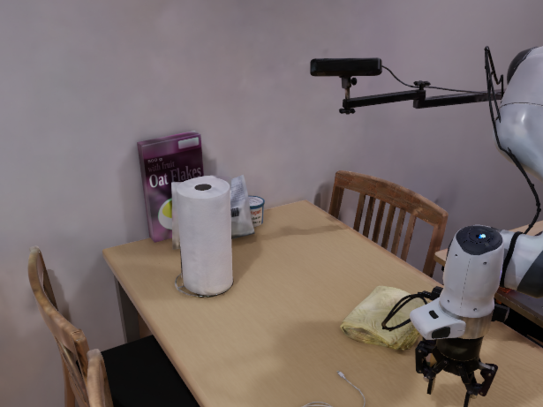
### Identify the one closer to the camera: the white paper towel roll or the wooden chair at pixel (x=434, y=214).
the white paper towel roll

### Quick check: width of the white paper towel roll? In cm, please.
13 cm

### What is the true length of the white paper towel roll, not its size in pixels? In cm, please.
31 cm

